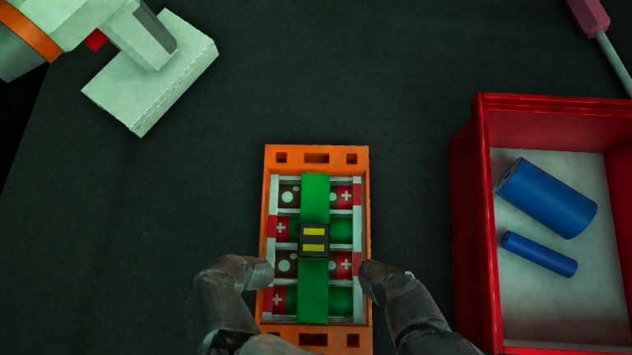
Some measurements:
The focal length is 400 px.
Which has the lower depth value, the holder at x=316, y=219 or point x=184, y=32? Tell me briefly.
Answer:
Looks like the holder at x=316, y=219.
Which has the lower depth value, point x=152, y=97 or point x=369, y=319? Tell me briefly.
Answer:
Looks like point x=369, y=319.
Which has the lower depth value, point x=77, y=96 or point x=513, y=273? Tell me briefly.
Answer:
Looks like point x=513, y=273.
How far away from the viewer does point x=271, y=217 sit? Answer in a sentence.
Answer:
It's roughly 27.9 cm from the lens.
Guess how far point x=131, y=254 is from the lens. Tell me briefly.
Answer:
Maybe 30.2 cm.
